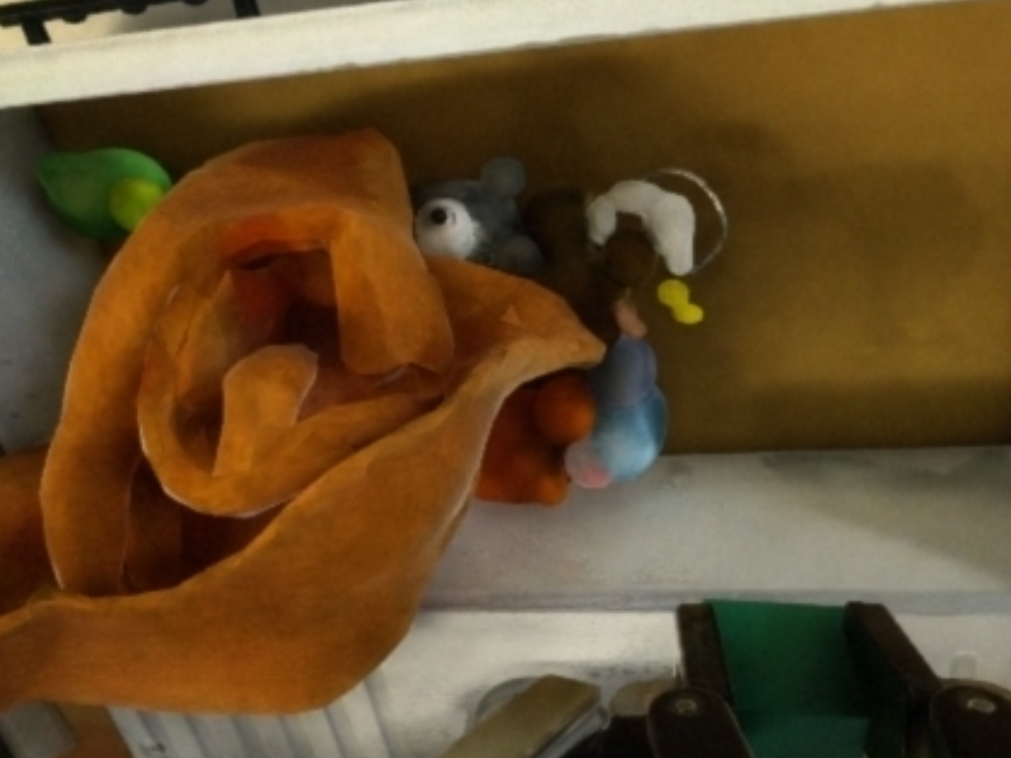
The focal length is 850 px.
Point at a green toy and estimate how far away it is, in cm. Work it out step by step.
Position in the image: (100, 211)
Edge pixels: (102, 150), (110, 240)
Apparent size = √((110 − 102)² + (240 − 150)²) = 90 px
Physical size ≈ 2.7 cm
Depth = focal length × physical size ÷ apparent size = 850 × 2.7 ÷ 90 = 25.5 cm
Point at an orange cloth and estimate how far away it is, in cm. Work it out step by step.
Position in the image: (211, 346)
Edge pixels: (60, 419), (371, 671)
Apparent size = √((371 − 60)² + (671 − 419)²) = 400 px
Physical size ≈ 10.5 cm
Depth = focal length × physical size ÷ apparent size = 850 × 10.5 ÷ 400 = 22.3 cm
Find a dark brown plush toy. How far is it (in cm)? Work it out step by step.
Position in the image: (577, 240)
Edge pixels: (557, 295), (683, 169)
Apparent size = √((683 − 557)² + (295 − 169)²) = 178 px
Physical size ≈ 5.2 cm
Depth = focal length × physical size ÷ apparent size = 850 × 5.2 ÷ 178 = 24.8 cm
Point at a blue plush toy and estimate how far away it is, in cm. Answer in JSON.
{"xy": [630, 433], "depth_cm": 28.1}
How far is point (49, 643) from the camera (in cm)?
21.9
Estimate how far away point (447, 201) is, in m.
0.252
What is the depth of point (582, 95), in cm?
26.4
